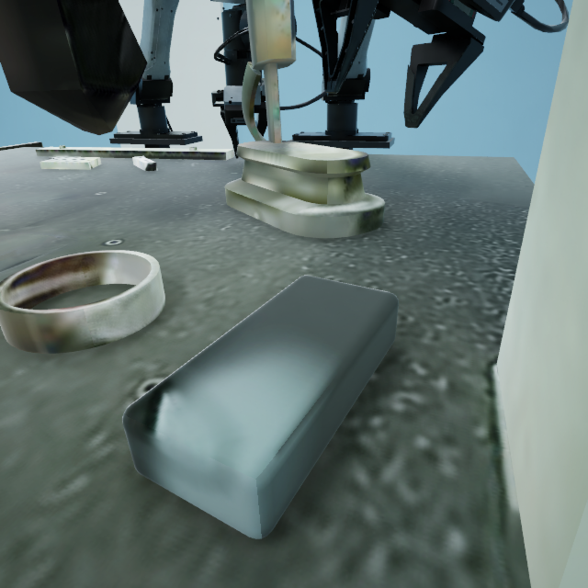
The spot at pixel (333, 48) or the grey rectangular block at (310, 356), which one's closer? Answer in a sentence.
Pretty sure it's the grey rectangular block at (310, 356).
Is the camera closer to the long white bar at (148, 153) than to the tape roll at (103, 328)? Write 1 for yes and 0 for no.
0
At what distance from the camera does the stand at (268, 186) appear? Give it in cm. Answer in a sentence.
It's 40.7 cm away.
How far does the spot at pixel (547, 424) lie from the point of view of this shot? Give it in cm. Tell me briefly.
10.5 cm.
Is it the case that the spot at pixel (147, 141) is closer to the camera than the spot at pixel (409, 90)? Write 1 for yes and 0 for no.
0
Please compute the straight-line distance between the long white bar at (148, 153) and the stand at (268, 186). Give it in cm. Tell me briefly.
Roughly 47.3 cm.
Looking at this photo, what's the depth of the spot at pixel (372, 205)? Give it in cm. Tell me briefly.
About 35.8 cm from the camera.
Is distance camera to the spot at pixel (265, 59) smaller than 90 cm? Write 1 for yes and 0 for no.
1
